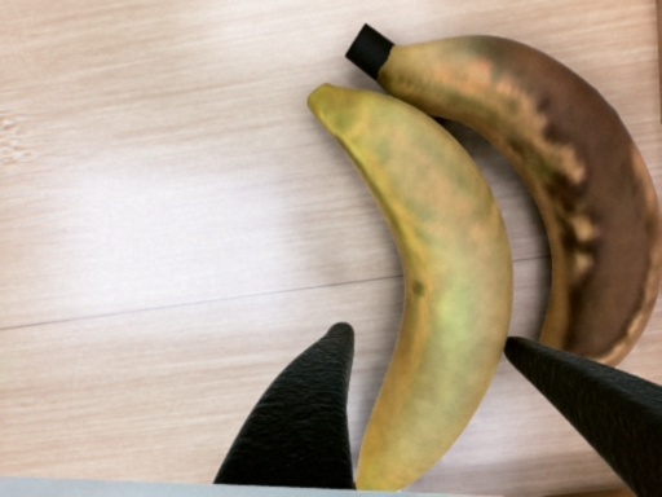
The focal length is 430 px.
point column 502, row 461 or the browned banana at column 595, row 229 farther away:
point column 502, row 461
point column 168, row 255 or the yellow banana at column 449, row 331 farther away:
point column 168, row 255
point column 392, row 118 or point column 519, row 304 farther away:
point column 519, row 304
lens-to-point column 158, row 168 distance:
18 centimeters
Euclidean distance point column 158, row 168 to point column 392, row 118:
10 centimeters
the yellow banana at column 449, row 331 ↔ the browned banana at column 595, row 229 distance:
6 centimeters
